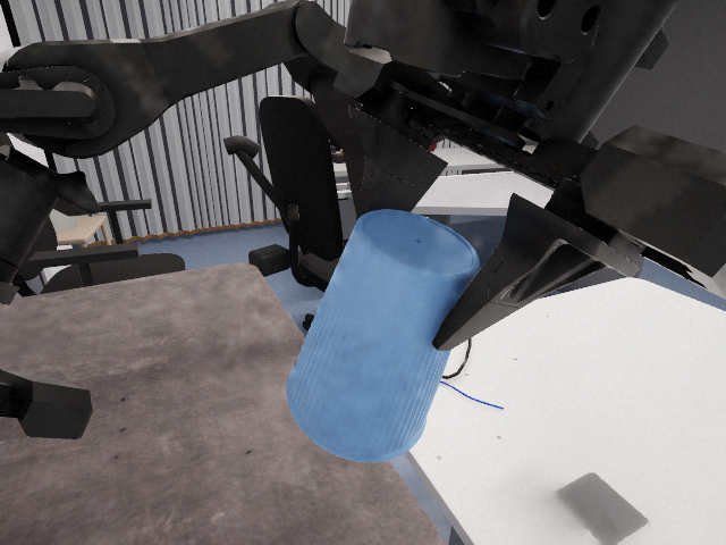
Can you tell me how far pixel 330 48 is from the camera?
0.326m

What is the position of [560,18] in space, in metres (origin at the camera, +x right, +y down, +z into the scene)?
(0.046, -0.059, 0.091)

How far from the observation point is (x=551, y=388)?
1.753 feet

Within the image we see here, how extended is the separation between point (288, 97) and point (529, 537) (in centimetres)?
123.3

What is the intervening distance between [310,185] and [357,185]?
3.000ft

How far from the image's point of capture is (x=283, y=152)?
4.611 feet

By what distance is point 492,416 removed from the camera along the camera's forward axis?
19.12 inches

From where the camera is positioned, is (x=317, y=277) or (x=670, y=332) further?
(x=317, y=277)

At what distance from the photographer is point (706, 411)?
501mm

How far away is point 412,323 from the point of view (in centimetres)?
16.2

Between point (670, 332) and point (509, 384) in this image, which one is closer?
point (509, 384)

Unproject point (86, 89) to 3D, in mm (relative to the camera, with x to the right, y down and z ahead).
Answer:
(-142, -94, 202)

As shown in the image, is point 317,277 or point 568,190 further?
point 317,277

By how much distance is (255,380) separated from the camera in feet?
1.729

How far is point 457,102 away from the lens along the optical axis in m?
0.173

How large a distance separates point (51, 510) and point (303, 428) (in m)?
0.326

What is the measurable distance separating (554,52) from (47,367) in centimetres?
68.2
